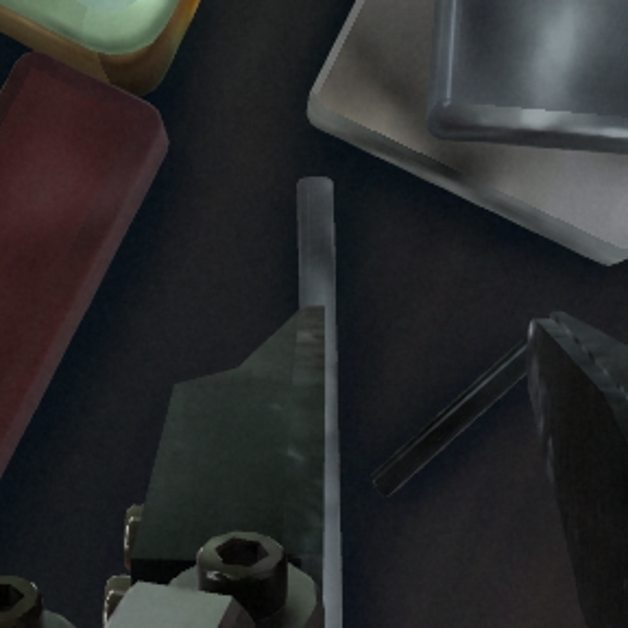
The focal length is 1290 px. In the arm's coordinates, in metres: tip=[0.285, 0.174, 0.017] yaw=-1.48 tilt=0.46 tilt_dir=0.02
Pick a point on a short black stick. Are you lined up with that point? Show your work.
Short black stick: pixel (426, 445)
Spot straight below the gripper: (358, 369)
Offset right in the image ≈ 0.012 m
Offset up in the image ≈ -0.014 m
Image right, in the arm's axes = (cos(yaw), sin(yaw)) = (cos(-1.48), sin(-1.48)) = (0.091, -0.996)
Image up, in the arm's axes = (-sin(yaw), cos(yaw)) = (0.996, 0.091)
Move = offset right * image right + offset up * image up = 0.012 * (0.091, -0.996) + (-0.014) * (0.996, 0.091) = (-0.013, -0.013) m
Goal = tip + move = (0.285, 0.174) + (-0.013, -0.013) = (0.272, 0.161) m
Distance to move = sqrt((-0.013)^2 + (-0.013)^2) = 0.018 m
Lined up (within 0.02 m)? 0.018 < 0.02, so yes
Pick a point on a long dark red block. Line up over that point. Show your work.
Long dark red block: pixel (40, 260)
Spot straight below the gripper: (358, 369)
Offset right in the image ≈ -0.056 m
Offset up in the image ≈ 0.015 m
Image right, in the arm's axes = (cos(yaw), sin(yaw)) = (cos(-1.48), sin(-1.48)) = (0.091, -0.996)
Image up, in the arm's axes = (-sin(yaw), cos(yaw)) = (0.996, 0.091)
Move = offset right * image right + offset up * image up = -0.056 * (0.091, -0.996) + 0.015 * (0.996, 0.091) = (0.010, 0.057) m
Goal = tip + move = (0.285, 0.174) + (0.010, 0.057) = (0.295, 0.231) m
Distance to move = sqrt(0.010^2 + 0.057^2) = 0.058 m
Lined up before the move (within 0.02 m)? 0.058 >= 0.02, so no
